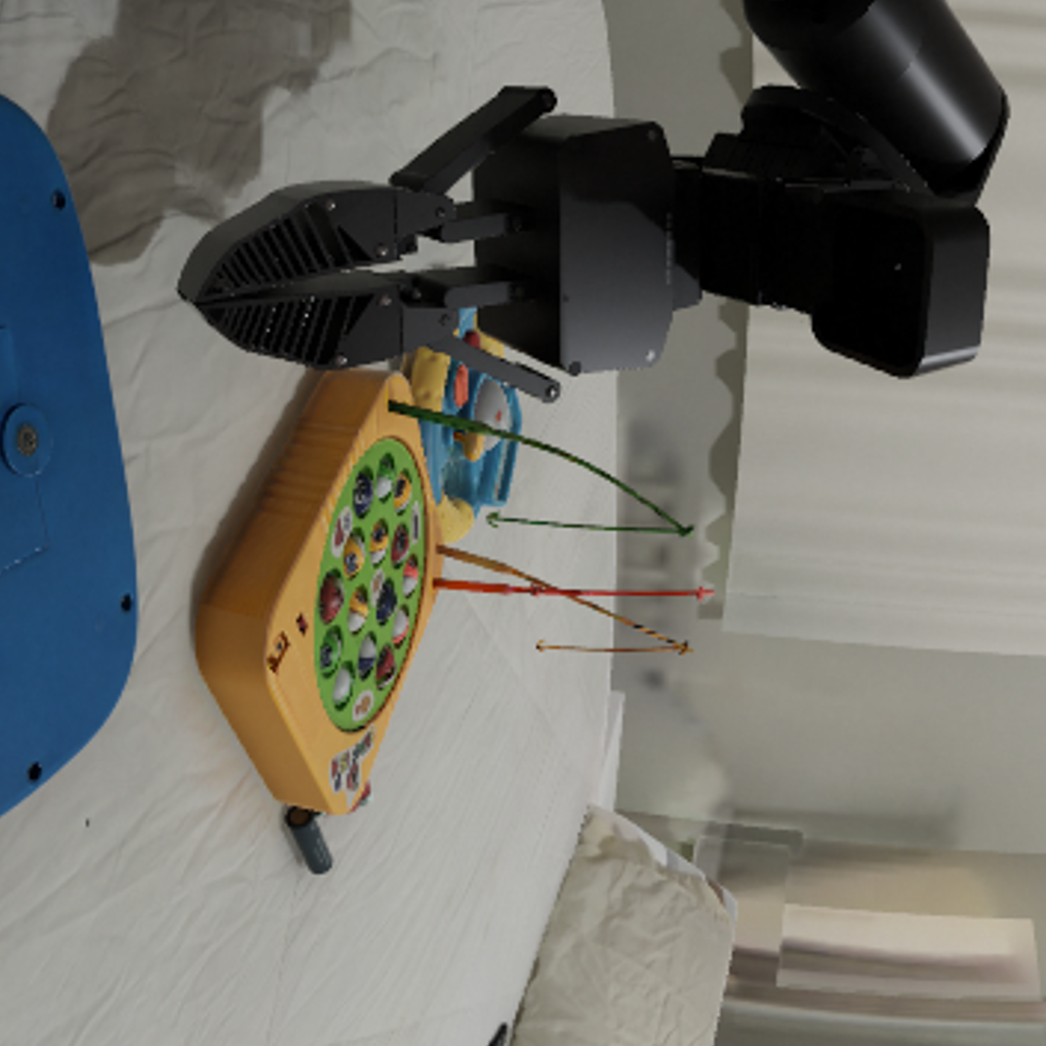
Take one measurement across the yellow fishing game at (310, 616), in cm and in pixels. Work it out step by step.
Actual size ~ 18.7 cm
Endpoints: (254, 765), (403, 376)
Size in the image = sqrt((403 - 254)**2 + (765 - 376)**2) = 417 px
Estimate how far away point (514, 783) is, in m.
0.933
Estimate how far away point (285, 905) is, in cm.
45.8
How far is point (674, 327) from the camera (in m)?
1.824
